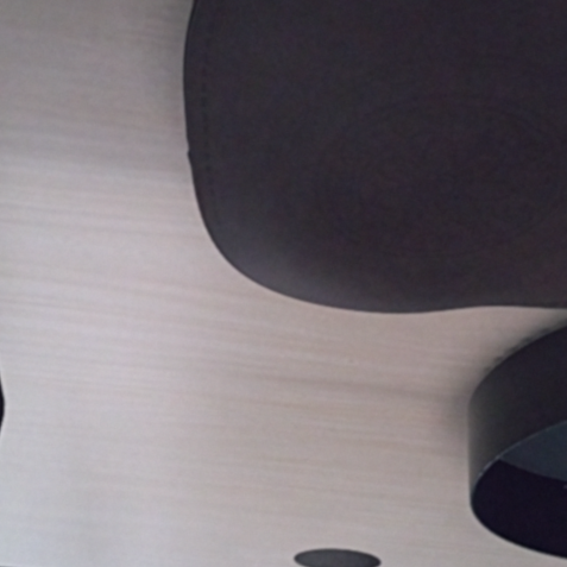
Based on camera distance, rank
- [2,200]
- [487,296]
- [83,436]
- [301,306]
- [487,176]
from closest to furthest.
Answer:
1. [487,176]
2. [487,296]
3. [2,200]
4. [301,306]
5. [83,436]

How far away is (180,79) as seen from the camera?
0.172 m

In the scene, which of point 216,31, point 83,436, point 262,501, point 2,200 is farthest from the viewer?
point 262,501

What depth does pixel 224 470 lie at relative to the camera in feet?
1.175

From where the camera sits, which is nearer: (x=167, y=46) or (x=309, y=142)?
(x=309, y=142)

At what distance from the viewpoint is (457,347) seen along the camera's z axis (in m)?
0.259

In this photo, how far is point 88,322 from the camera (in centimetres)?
25.9

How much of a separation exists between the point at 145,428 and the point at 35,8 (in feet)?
0.657

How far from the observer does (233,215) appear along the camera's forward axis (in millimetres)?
162

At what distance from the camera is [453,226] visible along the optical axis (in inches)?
6.35

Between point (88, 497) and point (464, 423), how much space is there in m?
0.192

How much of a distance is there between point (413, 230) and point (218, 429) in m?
0.181

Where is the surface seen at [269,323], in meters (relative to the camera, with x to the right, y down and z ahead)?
(-0.004, 0.012, 0.253)

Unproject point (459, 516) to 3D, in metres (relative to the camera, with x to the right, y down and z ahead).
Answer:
(0.082, 0.109, 0.390)

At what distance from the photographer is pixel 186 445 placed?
33.7 centimetres

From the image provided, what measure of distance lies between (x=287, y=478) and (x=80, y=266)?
0.168 meters

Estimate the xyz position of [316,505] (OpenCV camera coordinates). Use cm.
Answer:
(1.6, 10.4, 38.9)

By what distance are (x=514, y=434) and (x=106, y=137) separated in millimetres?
143

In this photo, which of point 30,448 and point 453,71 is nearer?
point 453,71

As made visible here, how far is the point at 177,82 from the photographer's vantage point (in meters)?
0.172

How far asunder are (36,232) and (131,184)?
0.036 metres

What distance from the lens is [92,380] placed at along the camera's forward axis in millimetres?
293

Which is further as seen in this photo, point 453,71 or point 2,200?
point 2,200
